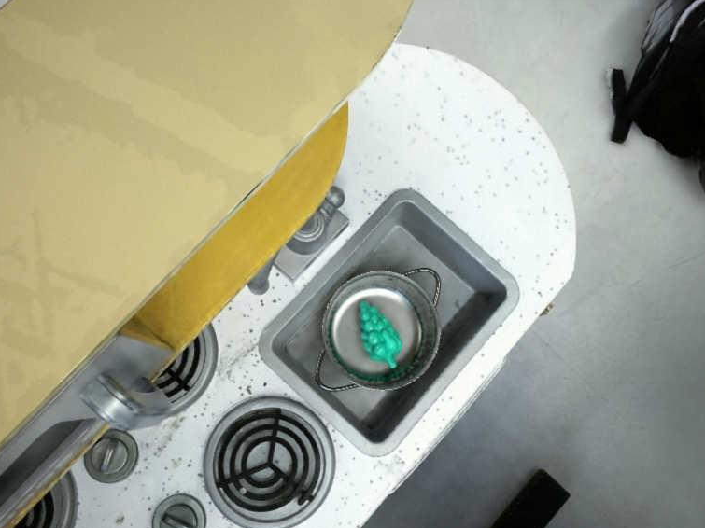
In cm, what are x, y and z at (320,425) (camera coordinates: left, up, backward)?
(3.3, -16.7, -72.5)

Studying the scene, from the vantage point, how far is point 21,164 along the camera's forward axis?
335 mm

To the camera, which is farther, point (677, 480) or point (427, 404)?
point (677, 480)

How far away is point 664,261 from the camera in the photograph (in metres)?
1.400

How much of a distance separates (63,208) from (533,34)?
1.320 meters

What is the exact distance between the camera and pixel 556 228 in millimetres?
795

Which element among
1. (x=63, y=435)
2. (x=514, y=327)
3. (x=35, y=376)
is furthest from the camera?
(x=514, y=327)

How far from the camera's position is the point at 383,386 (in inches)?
29.78

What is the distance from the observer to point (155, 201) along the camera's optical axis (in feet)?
1.105

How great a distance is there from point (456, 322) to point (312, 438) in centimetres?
23.1

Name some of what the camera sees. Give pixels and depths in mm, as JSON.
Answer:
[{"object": "stove knob", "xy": [105, 457], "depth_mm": 693}]

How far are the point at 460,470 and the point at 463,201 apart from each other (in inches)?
26.84

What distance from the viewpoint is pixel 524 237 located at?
790mm

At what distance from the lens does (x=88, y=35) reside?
0.348 m

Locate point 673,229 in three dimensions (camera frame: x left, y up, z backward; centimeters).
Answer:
(-64.8, 7.1, -141.3)

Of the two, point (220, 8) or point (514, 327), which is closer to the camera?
point (220, 8)

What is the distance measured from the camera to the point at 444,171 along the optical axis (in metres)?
0.796

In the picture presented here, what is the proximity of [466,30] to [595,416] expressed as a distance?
2.674 feet
